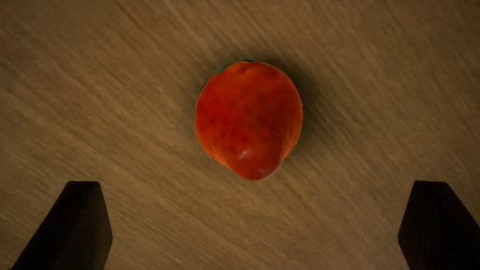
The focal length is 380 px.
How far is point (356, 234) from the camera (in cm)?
20.8
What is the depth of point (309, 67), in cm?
15.8
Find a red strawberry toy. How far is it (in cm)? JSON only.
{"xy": [259, 100], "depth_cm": 13.1}
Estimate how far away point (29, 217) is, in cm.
20.2
